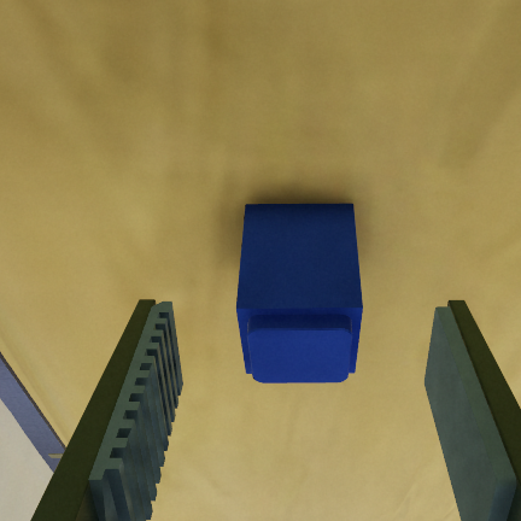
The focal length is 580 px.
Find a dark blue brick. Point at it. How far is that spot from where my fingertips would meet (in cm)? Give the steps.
Where the fingertips would meet: at (301, 345), depth ~ 13.2 cm
Dark blue brick: at (315, 304), depth ~ 14.6 cm
Ahead = object depth - fingertip depth = 14.6 - 13.2 = 1.4 cm
Right of the fingertips ~ 0.4 cm
Down from the fingertips ~ -0.8 cm
Total distance = sqrt(ahead**2 + right**2 + down**2) = sqrt(1.4**2 + 0.4**2 + (-0.8)**2) = 1.7 cm
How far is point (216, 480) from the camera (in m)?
0.334
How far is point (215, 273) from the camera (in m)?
0.195
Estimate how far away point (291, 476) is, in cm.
32.9
